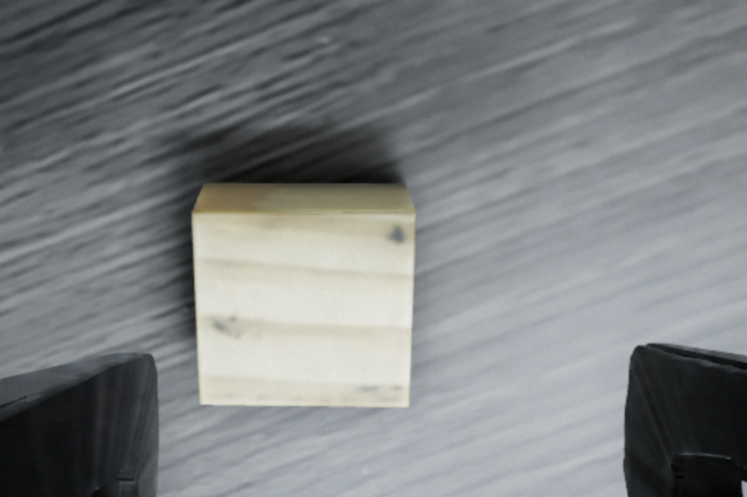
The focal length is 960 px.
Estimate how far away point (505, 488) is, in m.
0.16
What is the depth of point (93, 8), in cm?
13.3
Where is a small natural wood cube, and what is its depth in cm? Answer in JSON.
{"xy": [300, 253], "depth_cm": 12.9}
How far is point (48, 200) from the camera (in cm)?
14.1
